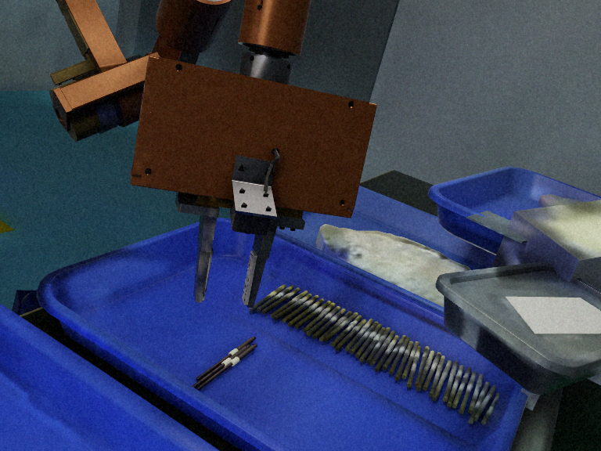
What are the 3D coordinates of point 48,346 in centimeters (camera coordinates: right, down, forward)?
(-18.1, 8.7, 41.9)

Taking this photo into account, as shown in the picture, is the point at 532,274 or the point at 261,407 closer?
the point at 261,407

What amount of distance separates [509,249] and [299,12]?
0.328m

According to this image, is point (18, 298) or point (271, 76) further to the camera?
point (18, 298)

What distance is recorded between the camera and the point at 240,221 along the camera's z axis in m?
0.372

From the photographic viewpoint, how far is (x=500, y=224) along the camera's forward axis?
587 millimetres

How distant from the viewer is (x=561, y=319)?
0.439 metres

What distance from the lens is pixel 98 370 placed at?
0.409m

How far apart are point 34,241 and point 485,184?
185.8 centimetres

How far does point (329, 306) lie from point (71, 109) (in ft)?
1.097

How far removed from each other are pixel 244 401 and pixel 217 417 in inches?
3.03

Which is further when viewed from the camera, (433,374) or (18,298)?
(18,298)

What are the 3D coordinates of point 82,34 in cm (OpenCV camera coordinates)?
(-22.7, -19.9, 60.9)

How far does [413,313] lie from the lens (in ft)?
2.043

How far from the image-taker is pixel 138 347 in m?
0.507

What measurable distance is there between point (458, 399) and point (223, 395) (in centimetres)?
22.0

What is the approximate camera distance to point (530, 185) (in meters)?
0.880

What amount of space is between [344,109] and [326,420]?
25.2cm

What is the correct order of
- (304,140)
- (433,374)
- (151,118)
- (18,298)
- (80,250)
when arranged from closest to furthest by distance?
(151,118) → (304,140) → (433,374) → (18,298) → (80,250)

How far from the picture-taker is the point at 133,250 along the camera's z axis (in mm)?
585

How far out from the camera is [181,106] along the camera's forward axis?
1.225 ft

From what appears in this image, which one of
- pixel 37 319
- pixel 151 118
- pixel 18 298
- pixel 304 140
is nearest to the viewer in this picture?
pixel 151 118

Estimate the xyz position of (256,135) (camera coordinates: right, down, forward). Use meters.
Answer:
(-0.029, -0.060, 0.390)
